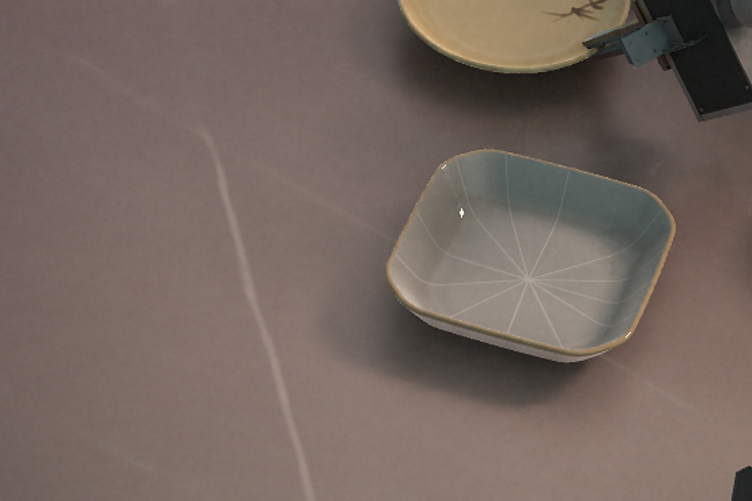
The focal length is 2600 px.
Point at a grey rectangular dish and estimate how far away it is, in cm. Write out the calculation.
Location: (540, 240)
Opposite edges: (408, 220), (652, 290)
Size in the image = √((652 - 408)² + (290 - 220)²) = 254 px
Physical size ≈ 20.0 cm
Distance from the camera = focal length × physical size / size in the image = 2600 × 20.0 / 254 = 204.7 cm
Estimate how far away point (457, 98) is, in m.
2.210
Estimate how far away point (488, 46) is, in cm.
222.6
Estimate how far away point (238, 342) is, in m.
1.996
